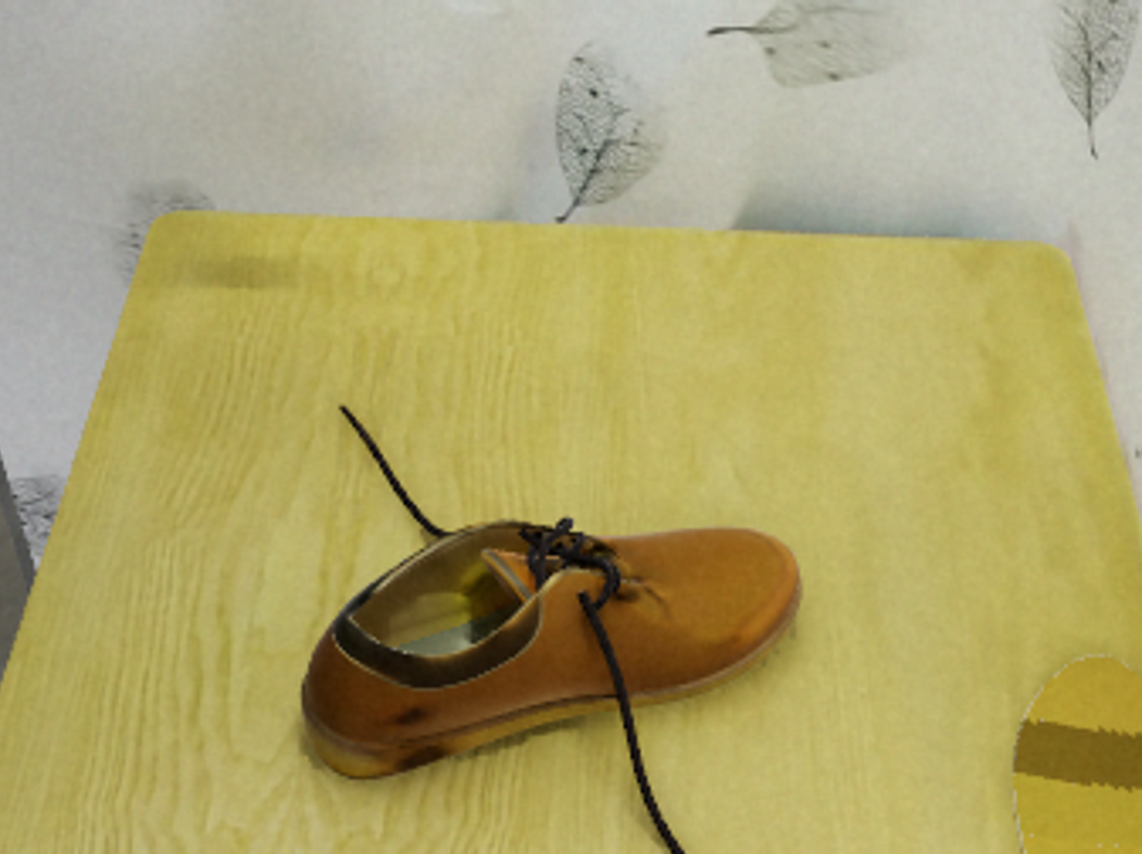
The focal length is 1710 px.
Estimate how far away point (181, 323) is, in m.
1.05
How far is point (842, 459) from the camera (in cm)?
98.6
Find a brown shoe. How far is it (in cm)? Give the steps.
Pixel: (703, 615)
Edges: (301, 684), (794, 555)
Apparent span = √((794 − 301)² + (684 − 555)²) = 510 px
Actual span ≈ 25.8 cm
Depth = focal length × actual span ÷ apparent span = 1710 × 25.8 ÷ 510 = 86.5 cm
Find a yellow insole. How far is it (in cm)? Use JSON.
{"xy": [1099, 754], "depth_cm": 84.5}
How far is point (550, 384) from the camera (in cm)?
102.3
